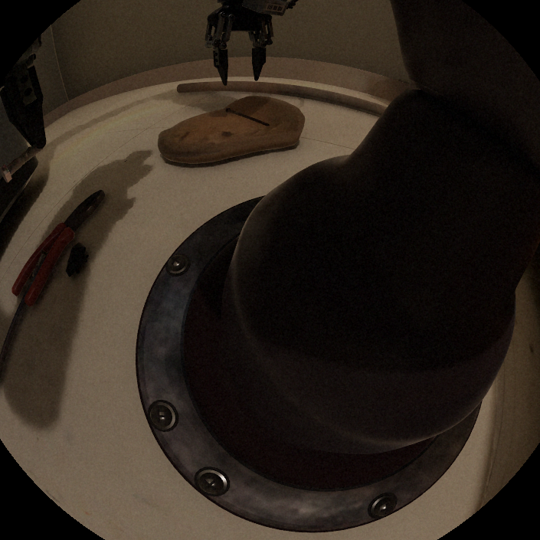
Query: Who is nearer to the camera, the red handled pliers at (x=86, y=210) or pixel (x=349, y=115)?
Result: red handled pliers at (x=86, y=210)
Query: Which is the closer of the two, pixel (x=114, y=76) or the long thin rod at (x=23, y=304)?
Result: long thin rod at (x=23, y=304)
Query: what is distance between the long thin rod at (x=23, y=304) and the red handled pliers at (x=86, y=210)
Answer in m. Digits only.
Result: 0.136
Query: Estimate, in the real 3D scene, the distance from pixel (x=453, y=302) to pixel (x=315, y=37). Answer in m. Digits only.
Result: 1.040
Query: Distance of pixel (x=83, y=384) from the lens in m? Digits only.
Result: 0.110
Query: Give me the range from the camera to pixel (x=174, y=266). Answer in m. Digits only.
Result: 0.106
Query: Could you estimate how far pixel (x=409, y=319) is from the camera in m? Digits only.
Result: 0.027
